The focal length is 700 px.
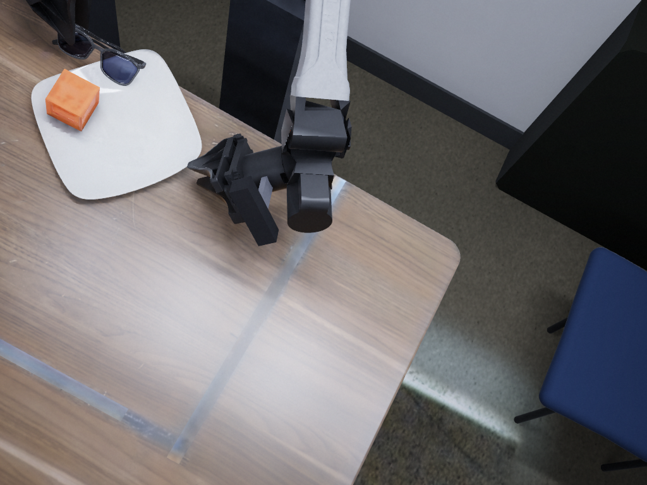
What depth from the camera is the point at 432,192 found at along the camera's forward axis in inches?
83.74

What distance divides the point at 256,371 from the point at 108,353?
197 mm

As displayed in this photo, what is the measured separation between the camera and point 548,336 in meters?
2.023

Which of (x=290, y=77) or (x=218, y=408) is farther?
(x=290, y=77)

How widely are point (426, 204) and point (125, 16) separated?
1090 millimetres

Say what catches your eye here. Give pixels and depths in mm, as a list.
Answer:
- white plate [130, 149]: 1027 mm
- dark grey sunglasses [126, 66]: 1033 mm
- orange cube [72, 97]: 973 mm

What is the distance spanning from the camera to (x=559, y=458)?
6.216 feet

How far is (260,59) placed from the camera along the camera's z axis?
1335 mm

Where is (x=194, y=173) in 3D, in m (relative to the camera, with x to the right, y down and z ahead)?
(-0.193, -0.102, 1.040)

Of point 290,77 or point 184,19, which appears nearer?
point 290,77

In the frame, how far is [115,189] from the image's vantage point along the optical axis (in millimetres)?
994

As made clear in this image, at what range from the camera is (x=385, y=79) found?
88.13 inches

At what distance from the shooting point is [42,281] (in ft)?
3.080

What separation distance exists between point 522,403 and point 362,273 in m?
1.100

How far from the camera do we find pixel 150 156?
3.370 feet

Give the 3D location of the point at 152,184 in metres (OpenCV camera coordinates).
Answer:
(-0.250, -0.085, 1.021)

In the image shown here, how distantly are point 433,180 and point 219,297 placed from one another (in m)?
1.292

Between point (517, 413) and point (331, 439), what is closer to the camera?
point (331, 439)
